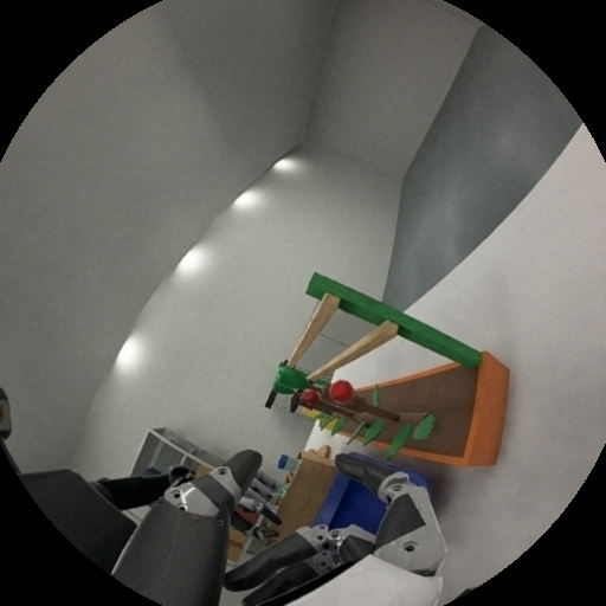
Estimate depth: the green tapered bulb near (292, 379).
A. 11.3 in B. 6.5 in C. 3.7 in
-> B. 6.5 in
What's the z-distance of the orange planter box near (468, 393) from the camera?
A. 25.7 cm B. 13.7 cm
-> B. 13.7 cm
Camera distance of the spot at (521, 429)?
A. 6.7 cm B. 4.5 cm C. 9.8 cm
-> C. 9.8 cm
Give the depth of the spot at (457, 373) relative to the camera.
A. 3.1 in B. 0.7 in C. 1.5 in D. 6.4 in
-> D. 6.4 in
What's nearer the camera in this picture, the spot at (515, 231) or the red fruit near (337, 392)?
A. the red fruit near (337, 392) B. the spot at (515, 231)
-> A. the red fruit near (337, 392)
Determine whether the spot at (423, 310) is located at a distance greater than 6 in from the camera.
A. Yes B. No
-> A. Yes
